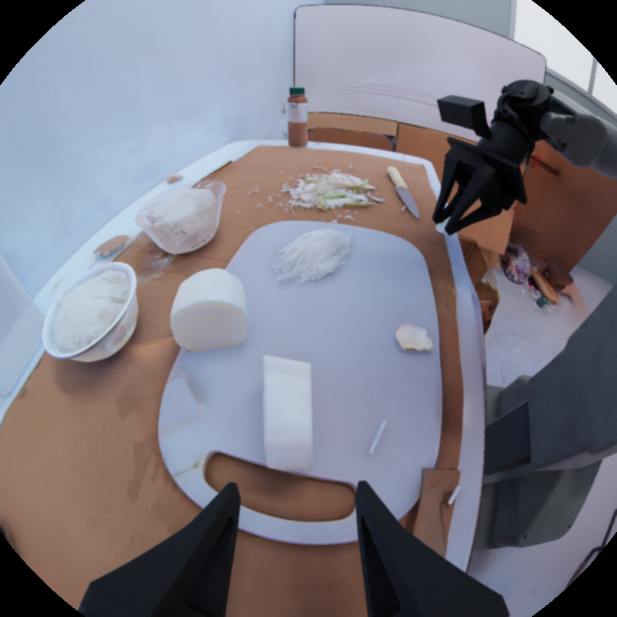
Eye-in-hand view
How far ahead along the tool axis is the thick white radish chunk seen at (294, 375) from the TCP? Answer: Around 48 mm.
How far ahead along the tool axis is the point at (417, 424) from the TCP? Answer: Around 62 mm.
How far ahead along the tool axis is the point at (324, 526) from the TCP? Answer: Around 10 mm.
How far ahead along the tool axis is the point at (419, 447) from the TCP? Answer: Around 48 mm.
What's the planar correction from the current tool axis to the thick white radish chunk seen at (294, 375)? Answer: 2 mm to the left and 33 mm up.
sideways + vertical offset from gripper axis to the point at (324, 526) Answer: 15 mm to the right and 55 mm down.
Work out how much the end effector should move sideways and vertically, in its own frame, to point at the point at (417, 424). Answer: 80 mm to the right and 19 mm down.
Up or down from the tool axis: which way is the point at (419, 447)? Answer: Down.
